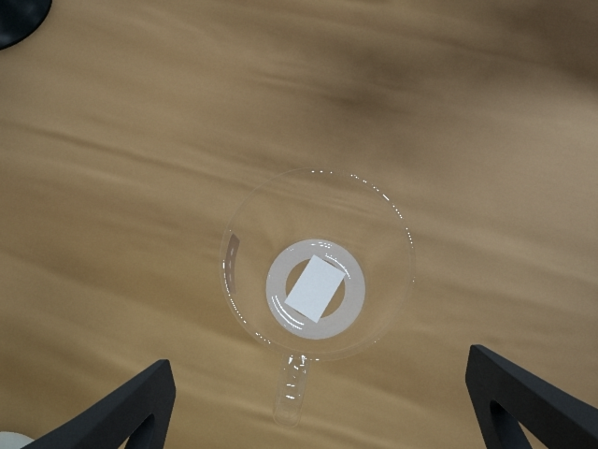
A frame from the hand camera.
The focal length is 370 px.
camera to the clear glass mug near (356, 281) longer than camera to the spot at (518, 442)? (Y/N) Y
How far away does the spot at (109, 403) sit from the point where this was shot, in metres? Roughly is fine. approx. 0.08 metres
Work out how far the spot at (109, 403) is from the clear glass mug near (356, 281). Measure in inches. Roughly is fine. approx. 6 inches
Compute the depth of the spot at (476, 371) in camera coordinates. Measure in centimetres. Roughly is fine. approx. 10 centimetres
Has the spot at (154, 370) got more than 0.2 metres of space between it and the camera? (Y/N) N
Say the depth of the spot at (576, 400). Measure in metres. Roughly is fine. approx. 0.07 metres
